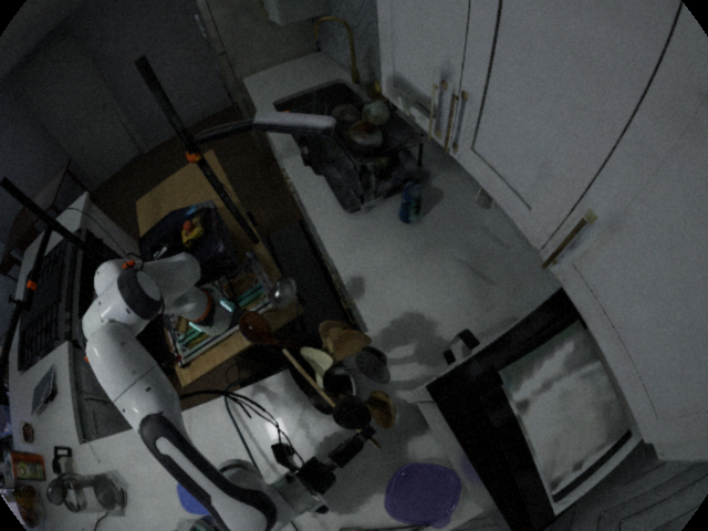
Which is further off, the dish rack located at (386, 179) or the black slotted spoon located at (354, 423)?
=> the dish rack
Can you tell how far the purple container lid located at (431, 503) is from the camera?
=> approx. 20.7 in
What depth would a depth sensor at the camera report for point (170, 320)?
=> approx. 41.2 in
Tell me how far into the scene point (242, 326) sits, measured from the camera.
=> approx. 24.5 in
